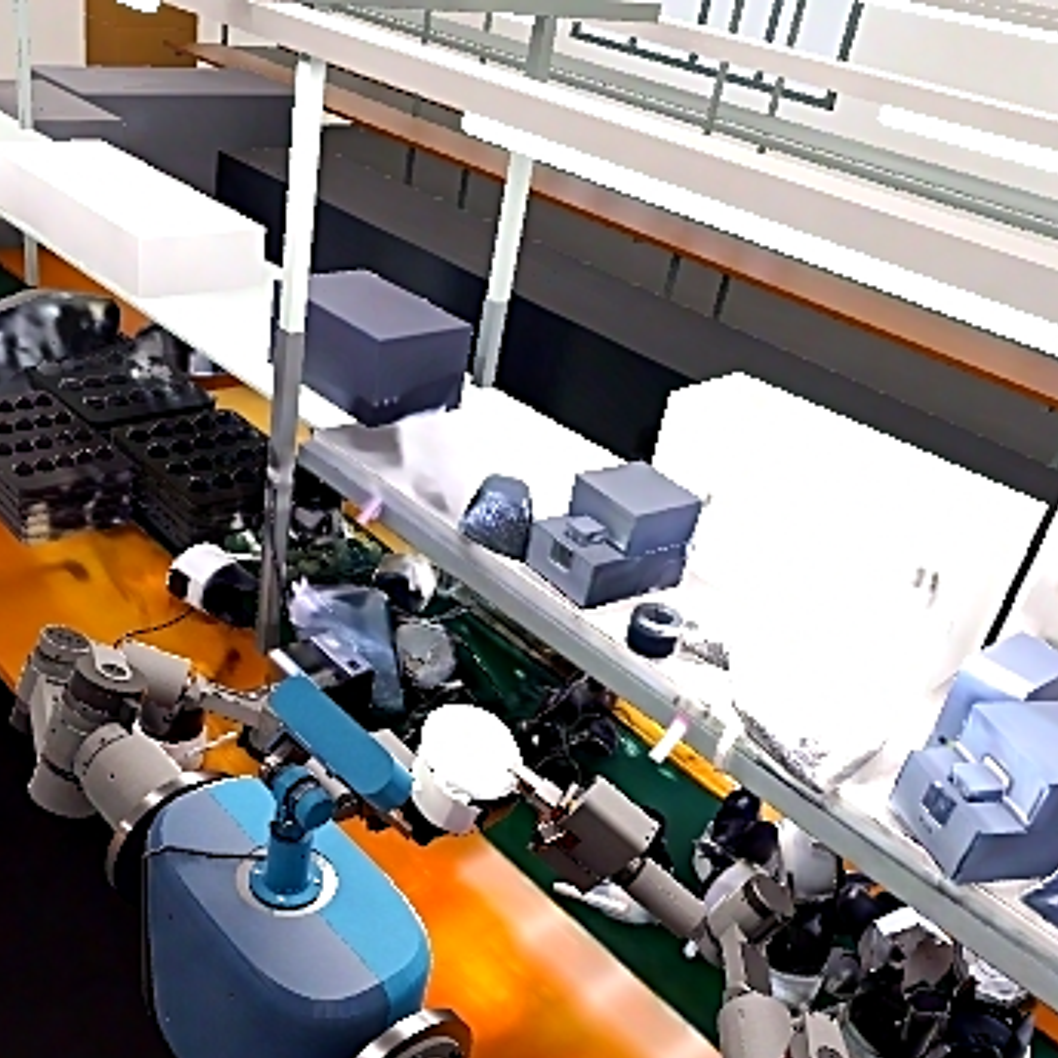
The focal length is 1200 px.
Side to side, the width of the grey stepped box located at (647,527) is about 0.19 m.
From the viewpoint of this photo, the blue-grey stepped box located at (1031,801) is 1.17 m away.
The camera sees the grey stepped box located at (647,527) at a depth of 1.54 m.
